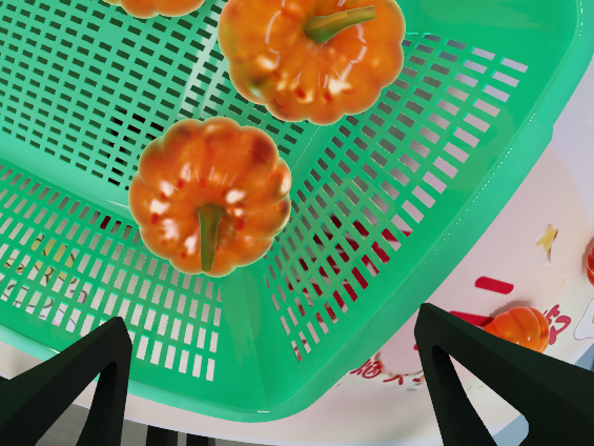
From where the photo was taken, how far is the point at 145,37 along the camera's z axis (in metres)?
0.161

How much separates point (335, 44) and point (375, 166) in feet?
0.193

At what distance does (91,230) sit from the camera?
0.185 meters

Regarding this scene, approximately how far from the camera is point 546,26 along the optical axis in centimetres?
10.0

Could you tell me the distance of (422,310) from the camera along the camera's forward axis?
0.367 ft

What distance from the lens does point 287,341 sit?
17.9cm

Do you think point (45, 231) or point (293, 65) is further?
point (45, 231)

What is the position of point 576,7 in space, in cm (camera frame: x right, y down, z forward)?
(10.2, -7.9, 8.5)

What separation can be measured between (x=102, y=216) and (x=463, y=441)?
0.701ft

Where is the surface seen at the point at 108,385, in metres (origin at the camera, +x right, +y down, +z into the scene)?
(-0.058, 0.050, 0.091)

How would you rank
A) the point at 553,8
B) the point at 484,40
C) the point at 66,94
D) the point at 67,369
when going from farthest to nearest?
the point at 66,94
the point at 484,40
the point at 553,8
the point at 67,369

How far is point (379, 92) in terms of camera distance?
5.98 inches

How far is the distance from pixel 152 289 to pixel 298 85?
13.1cm

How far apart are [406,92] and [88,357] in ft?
0.542

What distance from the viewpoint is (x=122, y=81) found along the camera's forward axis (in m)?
0.171

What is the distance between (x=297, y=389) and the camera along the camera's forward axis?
0.163 meters

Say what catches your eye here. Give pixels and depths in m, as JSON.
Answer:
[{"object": "green plastic basket", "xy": [503, 3], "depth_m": 0.113}]

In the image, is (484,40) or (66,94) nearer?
(484,40)
